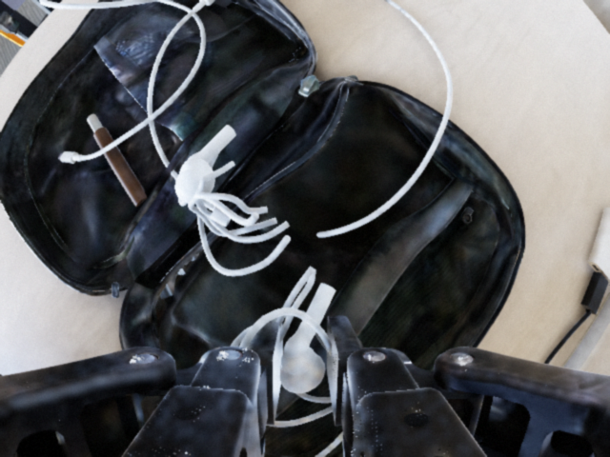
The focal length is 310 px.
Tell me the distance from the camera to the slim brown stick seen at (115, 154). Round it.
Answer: Around 16 cm.
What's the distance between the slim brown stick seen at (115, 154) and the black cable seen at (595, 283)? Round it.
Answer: It's about 36 cm.
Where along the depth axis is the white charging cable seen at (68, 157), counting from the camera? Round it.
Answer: About 16 cm from the camera.
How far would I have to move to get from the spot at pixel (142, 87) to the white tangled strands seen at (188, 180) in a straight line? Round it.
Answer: About 11 cm apart.
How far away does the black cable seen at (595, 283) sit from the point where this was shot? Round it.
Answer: Roughly 17 cm from the viewpoint.
